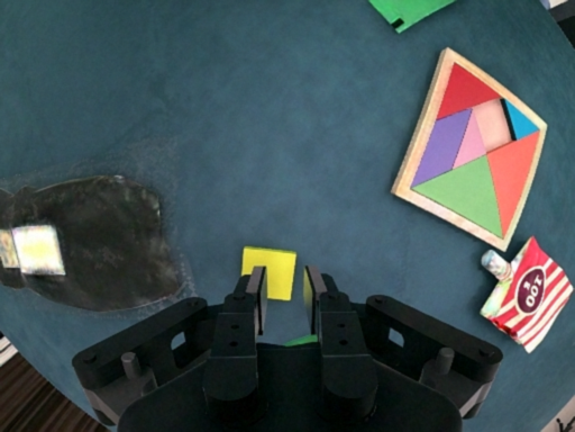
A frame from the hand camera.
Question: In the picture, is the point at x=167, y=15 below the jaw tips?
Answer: no

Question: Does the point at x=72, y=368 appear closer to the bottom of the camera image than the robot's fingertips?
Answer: yes

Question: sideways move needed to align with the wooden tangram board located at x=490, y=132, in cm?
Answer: 15.7 cm to the right

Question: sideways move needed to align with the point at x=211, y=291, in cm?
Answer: 5.4 cm to the left

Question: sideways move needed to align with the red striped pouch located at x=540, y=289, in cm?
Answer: 22.5 cm to the right

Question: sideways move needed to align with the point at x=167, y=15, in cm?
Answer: 8.5 cm to the left

